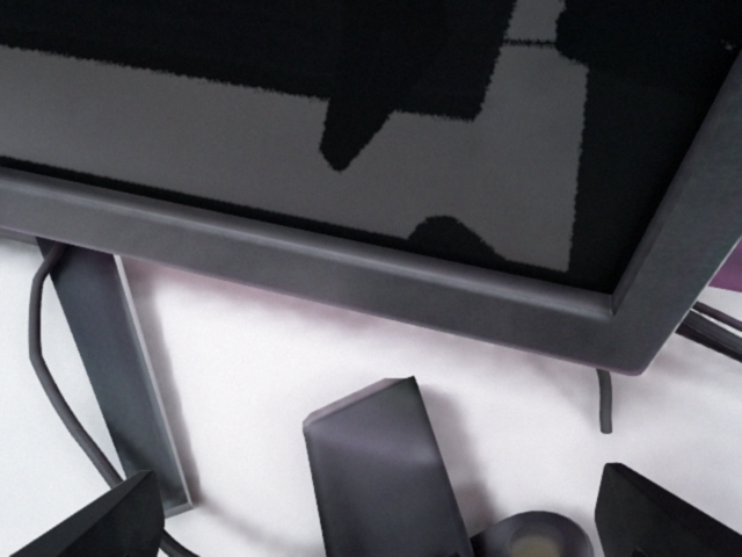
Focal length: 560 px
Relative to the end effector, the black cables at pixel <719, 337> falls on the right.
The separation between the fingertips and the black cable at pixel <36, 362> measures fourteen centimetres.
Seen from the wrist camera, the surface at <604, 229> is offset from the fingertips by four centimetres right.
